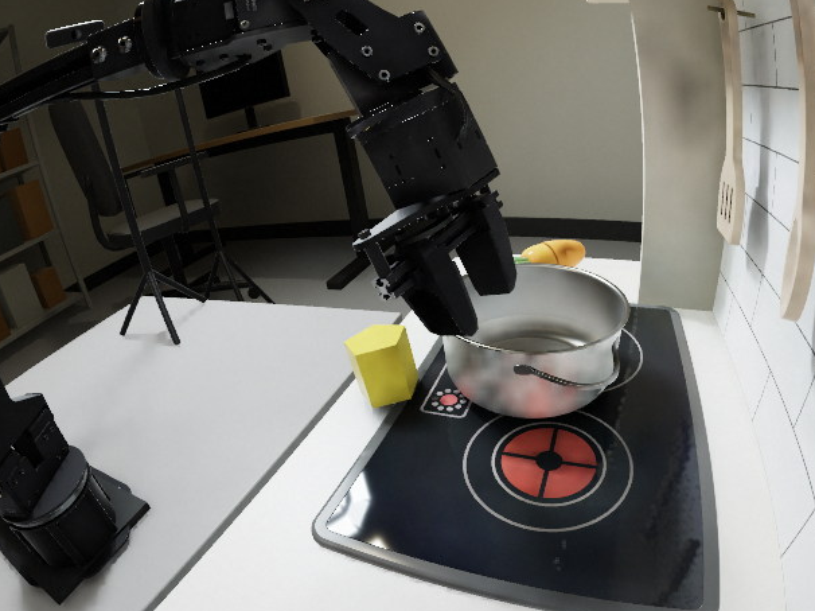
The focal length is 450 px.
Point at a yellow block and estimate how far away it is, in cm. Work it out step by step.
Position in the image: (390, 368)
Endpoints: (372, 325), (393, 403)
Span in pixels = √((393 − 372)² + (403 − 325)²) = 81 px
True span ≈ 5.2 cm
Depth = focal length × true span ÷ span in pixels = 450 × 5.2 ÷ 81 = 28.9 cm
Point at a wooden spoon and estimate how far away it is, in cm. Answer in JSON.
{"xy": [811, 154], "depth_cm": 9.3}
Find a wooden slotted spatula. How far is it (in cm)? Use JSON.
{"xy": [730, 209], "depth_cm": 19.9}
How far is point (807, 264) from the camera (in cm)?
10.5
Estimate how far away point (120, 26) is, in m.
0.164
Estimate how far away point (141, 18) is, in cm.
15.4
